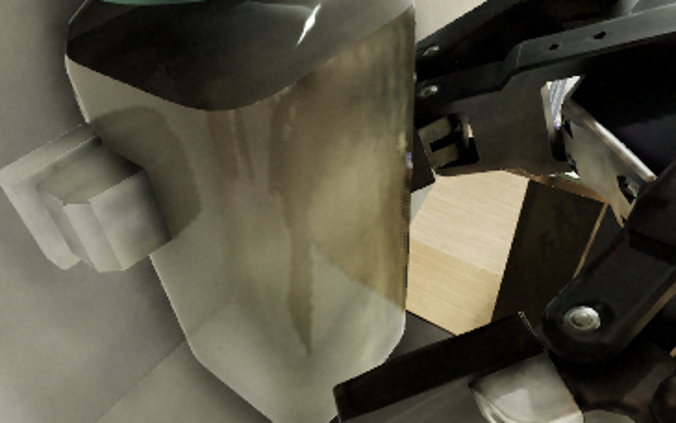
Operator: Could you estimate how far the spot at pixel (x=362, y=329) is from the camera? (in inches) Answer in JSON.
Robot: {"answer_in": 4.6}
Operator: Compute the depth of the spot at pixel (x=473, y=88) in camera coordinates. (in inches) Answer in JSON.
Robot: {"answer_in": 5.3}
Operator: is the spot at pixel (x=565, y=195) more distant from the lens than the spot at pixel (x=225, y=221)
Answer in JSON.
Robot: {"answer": true}
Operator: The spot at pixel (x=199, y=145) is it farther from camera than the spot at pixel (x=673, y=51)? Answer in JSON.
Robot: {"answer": false}
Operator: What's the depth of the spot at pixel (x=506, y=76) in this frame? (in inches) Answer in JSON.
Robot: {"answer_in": 5.1}
